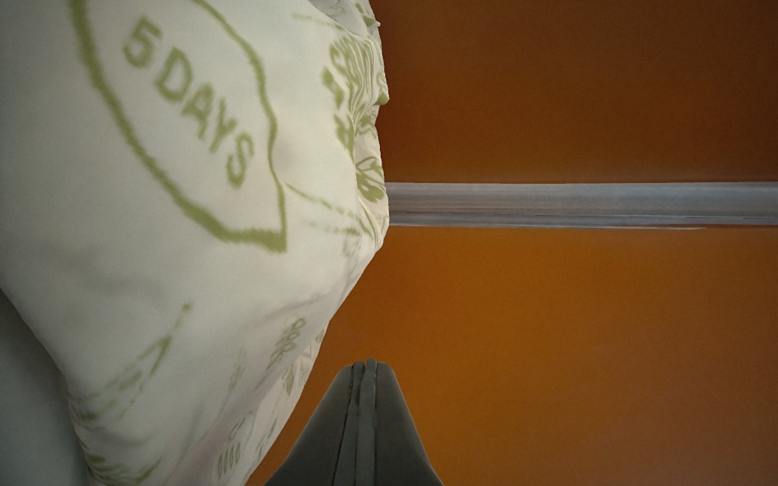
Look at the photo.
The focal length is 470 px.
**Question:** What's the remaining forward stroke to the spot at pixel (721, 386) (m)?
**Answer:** 0.237 meters.

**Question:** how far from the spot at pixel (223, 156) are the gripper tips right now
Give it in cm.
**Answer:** 5.2 centimeters.

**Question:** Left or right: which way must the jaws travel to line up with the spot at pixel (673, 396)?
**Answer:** Right.

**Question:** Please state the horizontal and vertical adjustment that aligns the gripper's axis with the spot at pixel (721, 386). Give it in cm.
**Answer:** 29.5 centimeters to the right and 23.0 centimeters down.

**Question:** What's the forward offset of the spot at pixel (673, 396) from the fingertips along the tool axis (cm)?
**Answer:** 23.3 centimeters.

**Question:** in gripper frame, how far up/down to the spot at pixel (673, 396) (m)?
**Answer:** 0.236 meters down.

